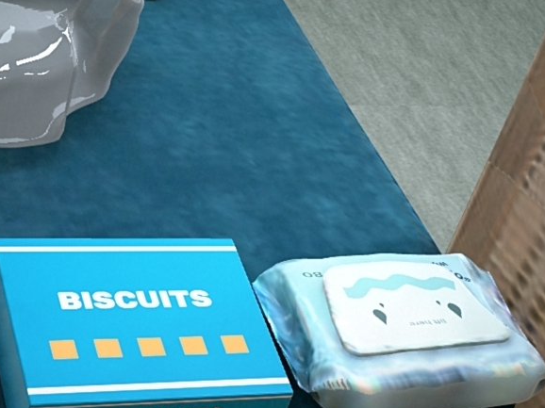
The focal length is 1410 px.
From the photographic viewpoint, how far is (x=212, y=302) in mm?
881

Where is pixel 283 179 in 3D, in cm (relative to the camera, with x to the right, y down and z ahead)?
(0.8, -1.9, 108.2)

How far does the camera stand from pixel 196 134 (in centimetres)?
109.8

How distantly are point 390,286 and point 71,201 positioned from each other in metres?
0.235

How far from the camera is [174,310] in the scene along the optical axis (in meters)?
0.866

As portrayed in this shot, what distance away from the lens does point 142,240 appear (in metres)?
0.909

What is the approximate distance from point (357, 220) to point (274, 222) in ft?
0.227

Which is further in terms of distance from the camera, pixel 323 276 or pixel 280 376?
pixel 323 276

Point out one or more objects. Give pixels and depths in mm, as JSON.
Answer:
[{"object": "blue cookie box", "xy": [149, 335], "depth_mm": 843}, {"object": "light blue wet wipes pack", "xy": [341, 338], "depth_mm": 885}]

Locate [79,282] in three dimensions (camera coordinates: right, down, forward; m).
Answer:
(-0.118, 0.048, 0.863)

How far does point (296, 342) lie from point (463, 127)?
1.781m

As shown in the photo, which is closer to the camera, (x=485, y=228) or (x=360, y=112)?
(x=485, y=228)

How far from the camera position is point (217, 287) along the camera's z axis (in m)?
0.893

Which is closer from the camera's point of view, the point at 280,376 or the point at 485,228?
the point at 280,376

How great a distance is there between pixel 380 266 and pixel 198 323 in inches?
5.93

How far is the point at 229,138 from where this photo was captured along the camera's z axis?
1.106 metres

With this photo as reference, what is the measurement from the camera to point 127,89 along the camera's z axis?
3.676 ft

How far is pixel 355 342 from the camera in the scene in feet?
2.902
